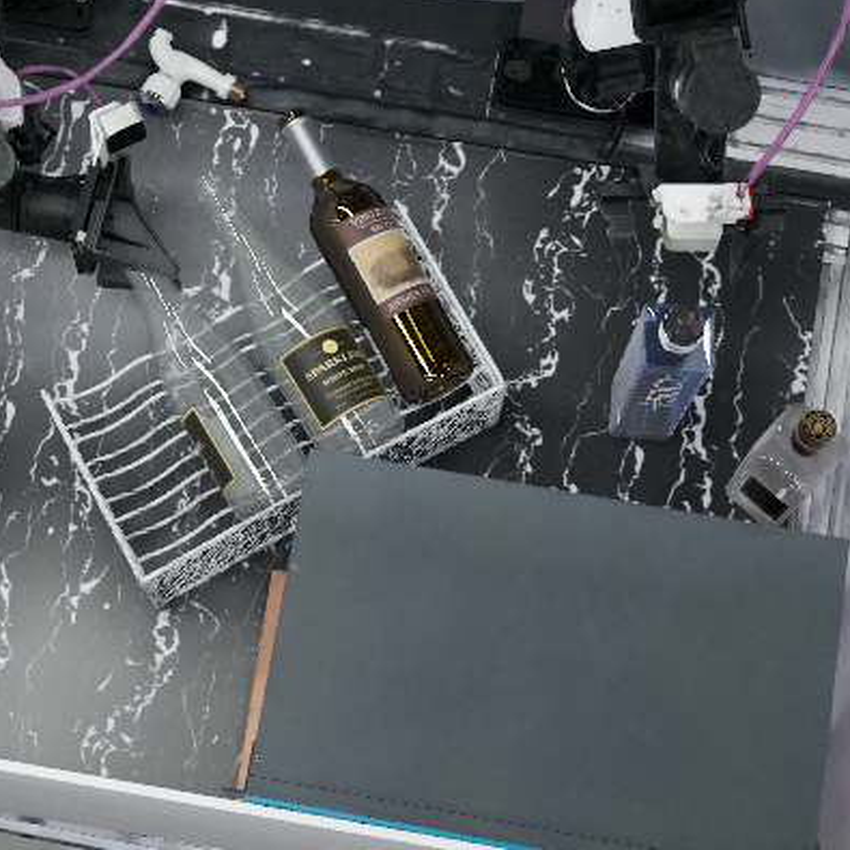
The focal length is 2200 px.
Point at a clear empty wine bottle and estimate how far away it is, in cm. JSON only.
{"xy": [356, 425], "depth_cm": 191.5}
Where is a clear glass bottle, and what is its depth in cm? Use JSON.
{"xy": [233, 418], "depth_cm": 192.3}
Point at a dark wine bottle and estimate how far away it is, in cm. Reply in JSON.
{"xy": [353, 218], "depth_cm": 196.3}
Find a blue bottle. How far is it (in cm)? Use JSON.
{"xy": [646, 381], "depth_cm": 186.8}
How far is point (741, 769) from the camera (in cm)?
170.4
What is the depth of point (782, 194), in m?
2.138
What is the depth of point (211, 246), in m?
2.156
